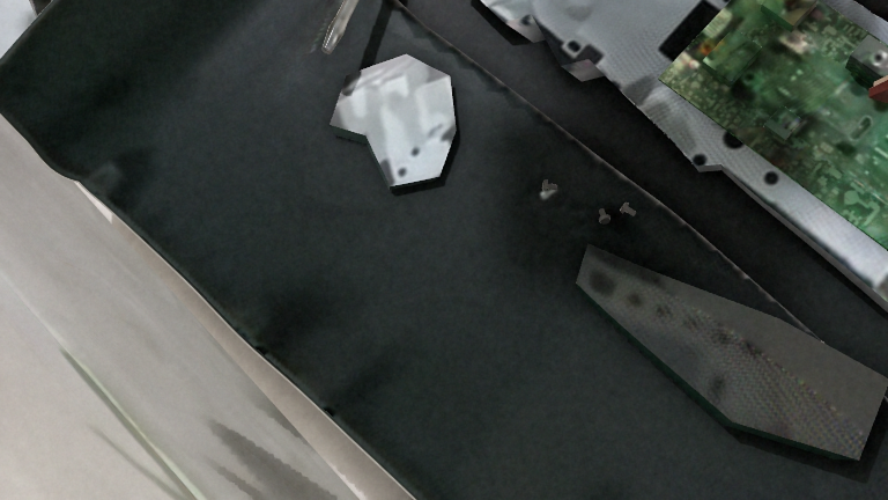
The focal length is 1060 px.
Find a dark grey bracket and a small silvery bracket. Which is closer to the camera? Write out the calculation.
Dark grey bracket: at (763, 354), depth ~ 45.6 cm
Small silvery bracket: at (400, 130), depth ~ 52.3 cm
Depths: 45.6 < 52.3
Closer: dark grey bracket
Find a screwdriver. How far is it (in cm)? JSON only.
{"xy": [333, 32], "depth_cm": 51.7}
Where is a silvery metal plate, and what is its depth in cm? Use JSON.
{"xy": [600, 46], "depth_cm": 51.8}
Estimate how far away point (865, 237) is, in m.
0.468
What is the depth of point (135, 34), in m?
0.553
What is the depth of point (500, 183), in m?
0.512
